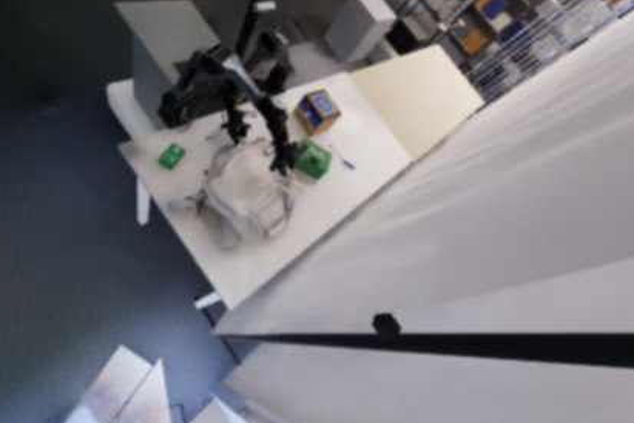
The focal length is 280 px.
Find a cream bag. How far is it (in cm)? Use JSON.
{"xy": [239, 207], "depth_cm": 101.5}
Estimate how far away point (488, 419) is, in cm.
50.1
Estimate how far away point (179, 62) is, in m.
1.333
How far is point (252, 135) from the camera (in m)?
1.342
